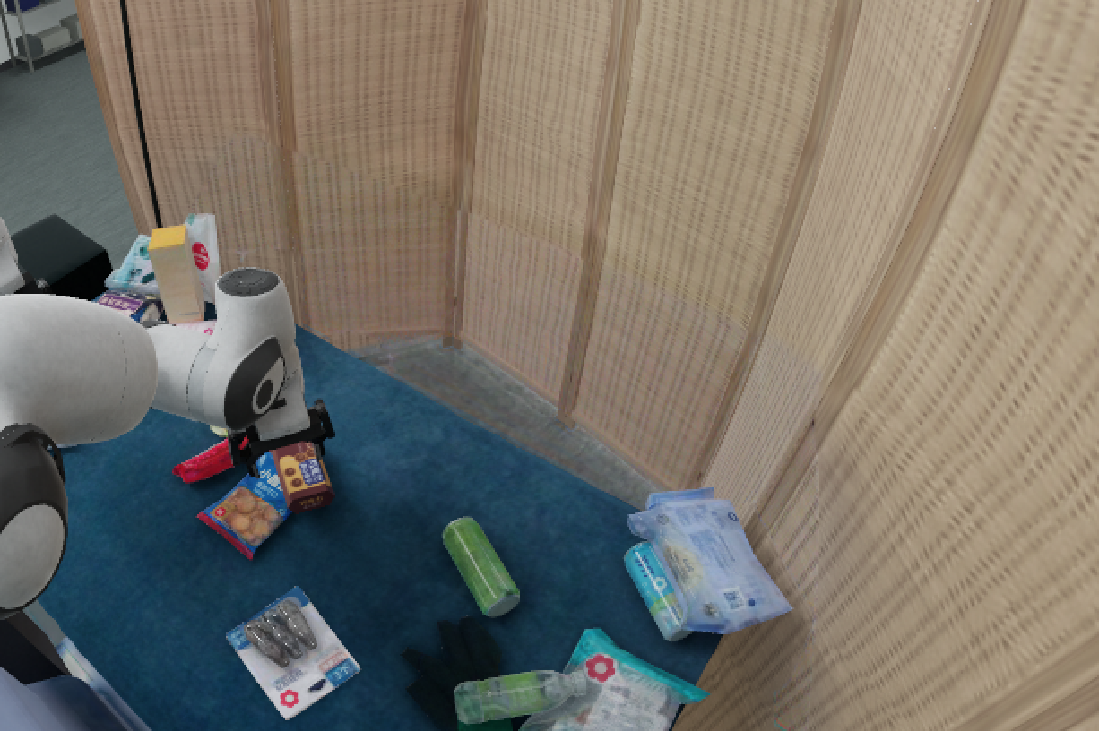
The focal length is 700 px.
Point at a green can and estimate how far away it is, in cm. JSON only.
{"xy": [468, 559], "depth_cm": 93.3}
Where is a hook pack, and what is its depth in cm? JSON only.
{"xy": [302, 670], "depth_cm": 85.0}
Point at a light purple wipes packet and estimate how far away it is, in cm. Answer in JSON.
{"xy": [692, 536], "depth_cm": 92.8}
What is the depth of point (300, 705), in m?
0.814
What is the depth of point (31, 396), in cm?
37.7
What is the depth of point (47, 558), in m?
0.336
